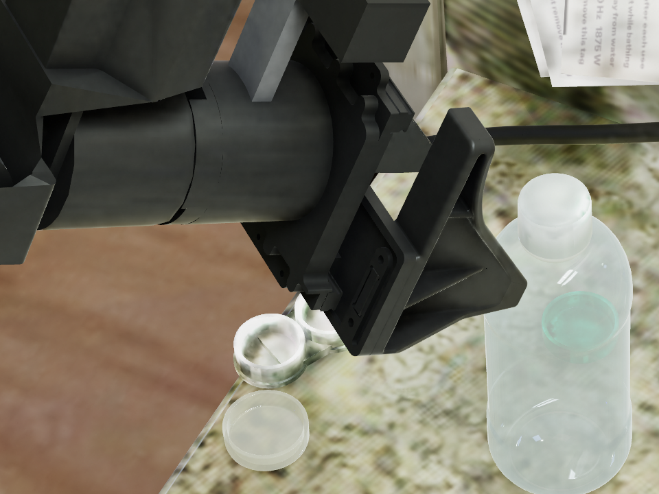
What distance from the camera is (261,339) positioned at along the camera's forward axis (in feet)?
4.74

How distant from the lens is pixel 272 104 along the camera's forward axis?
1.15m

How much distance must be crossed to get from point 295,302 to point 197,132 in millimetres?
322

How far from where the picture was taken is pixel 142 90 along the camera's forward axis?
1095 mm

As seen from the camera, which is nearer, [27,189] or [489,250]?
[27,189]

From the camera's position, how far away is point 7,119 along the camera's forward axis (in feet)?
3.62

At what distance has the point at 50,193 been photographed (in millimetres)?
1091

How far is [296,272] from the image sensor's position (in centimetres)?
118.6

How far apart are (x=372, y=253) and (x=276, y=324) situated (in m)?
0.27

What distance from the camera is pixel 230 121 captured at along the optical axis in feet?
3.74

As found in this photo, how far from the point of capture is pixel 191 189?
3.732ft

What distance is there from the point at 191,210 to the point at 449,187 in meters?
0.09

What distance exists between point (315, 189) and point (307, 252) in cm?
2.6

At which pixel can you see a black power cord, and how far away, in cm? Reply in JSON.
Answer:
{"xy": [571, 135], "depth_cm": 144.4}

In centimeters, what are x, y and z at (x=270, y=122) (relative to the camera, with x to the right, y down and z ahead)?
(-2.0, -4.3, 115.0)

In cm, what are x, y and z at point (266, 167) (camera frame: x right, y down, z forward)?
(-2.2, -2.8, 115.0)

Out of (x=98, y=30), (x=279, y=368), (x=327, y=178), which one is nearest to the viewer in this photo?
(x=98, y=30)
